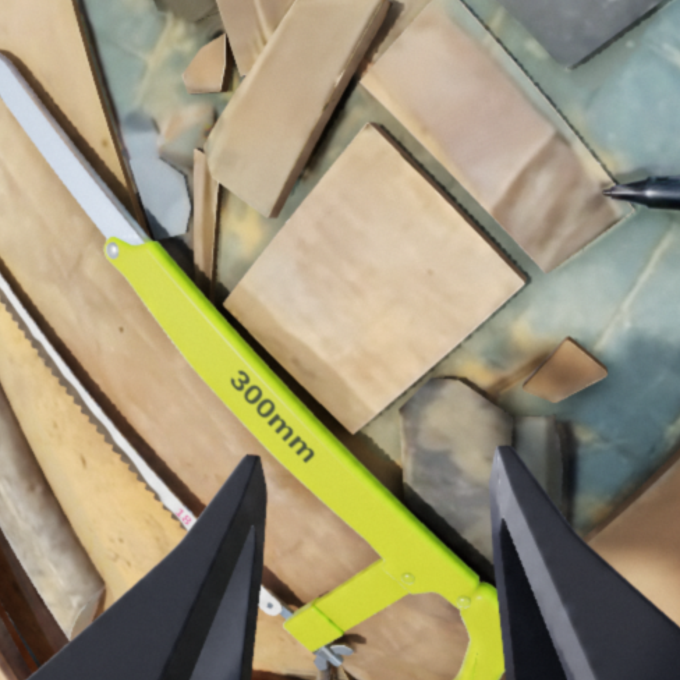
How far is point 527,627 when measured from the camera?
11.2 centimetres

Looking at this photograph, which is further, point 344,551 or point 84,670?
point 344,551

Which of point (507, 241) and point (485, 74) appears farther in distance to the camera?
point (507, 241)

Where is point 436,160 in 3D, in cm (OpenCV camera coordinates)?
(3.5, -6.4, 22.2)

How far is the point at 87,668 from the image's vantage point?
74mm

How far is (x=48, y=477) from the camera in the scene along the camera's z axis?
0.36m

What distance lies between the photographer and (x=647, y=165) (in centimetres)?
19.4

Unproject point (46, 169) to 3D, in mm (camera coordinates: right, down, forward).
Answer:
(-144, -78, 279)

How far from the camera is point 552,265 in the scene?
0.21 metres

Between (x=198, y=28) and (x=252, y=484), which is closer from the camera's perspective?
(x=252, y=484)

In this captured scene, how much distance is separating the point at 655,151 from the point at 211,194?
6.85 inches

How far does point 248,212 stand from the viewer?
0.26 meters

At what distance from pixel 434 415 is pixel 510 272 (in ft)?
0.22

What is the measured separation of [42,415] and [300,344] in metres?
0.18

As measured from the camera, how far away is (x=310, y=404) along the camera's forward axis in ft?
0.90

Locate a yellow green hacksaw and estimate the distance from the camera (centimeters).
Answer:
[167,286], 25.8 centimeters

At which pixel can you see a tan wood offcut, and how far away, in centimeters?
[360,236], 23.3 centimeters

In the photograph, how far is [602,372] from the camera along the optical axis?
0.714 feet
